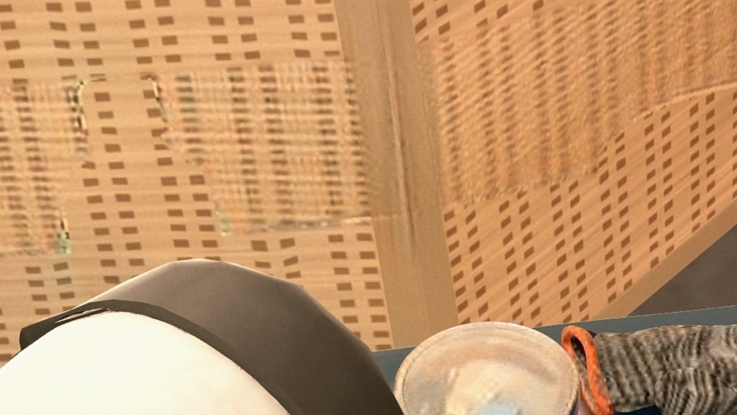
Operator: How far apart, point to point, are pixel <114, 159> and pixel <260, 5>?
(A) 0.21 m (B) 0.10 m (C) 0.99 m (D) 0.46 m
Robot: A
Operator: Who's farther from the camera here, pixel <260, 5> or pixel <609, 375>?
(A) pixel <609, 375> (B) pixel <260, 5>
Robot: B
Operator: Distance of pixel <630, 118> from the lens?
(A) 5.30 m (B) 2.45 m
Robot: B
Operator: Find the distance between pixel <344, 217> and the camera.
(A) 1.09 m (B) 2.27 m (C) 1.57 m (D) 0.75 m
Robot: B
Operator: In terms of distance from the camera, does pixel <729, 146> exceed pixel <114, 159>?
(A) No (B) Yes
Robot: B
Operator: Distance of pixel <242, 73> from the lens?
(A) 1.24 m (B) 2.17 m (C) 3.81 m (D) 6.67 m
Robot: B
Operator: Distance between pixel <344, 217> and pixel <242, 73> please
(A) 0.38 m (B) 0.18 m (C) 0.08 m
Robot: B
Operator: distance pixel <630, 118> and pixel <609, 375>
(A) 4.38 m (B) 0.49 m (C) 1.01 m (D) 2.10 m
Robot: C
